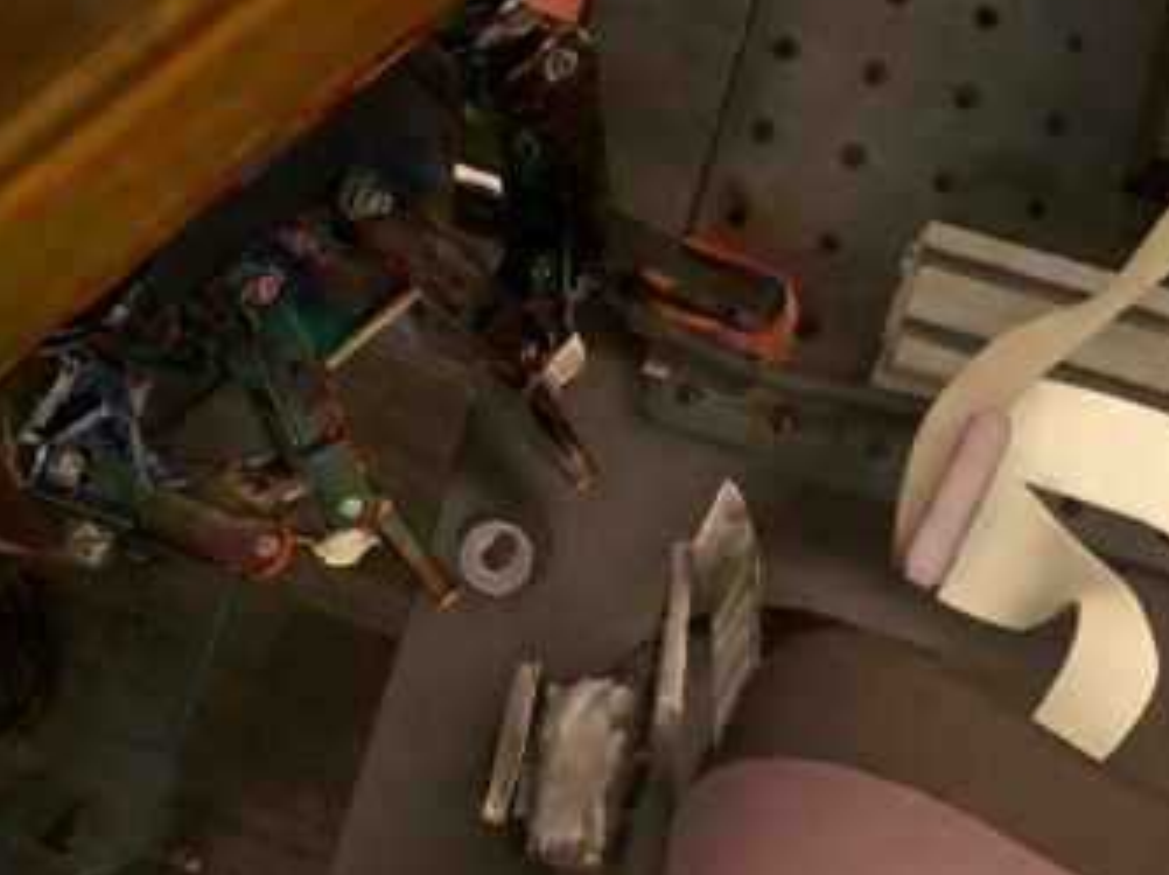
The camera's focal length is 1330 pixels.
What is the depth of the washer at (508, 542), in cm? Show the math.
True size: about 2.5 cm
Edge pixels: (471, 580), (538, 513)
Size in pixels = sqrt((538 - 471)^2 + (580 - 513)^2) = 95 px
Depth = focal length * true size / size in pixels = 1330 * 2.5 / 95 = 35.0 cm
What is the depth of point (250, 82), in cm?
13.3
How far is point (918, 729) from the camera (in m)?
0.182
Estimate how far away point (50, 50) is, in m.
0.125
